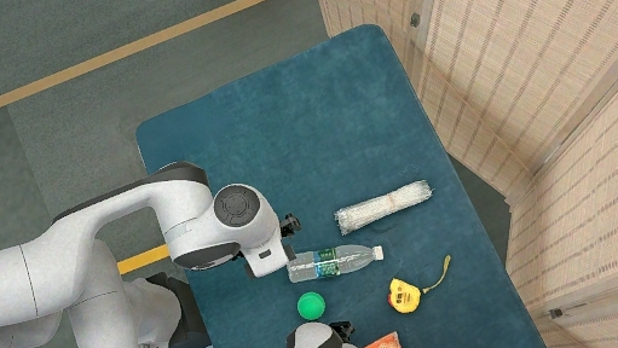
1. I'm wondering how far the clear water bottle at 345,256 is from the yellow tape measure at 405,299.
0.17 m
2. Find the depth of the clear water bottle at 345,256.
1.62 m
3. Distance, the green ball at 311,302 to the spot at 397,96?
0.57 m
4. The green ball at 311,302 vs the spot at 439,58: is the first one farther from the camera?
no
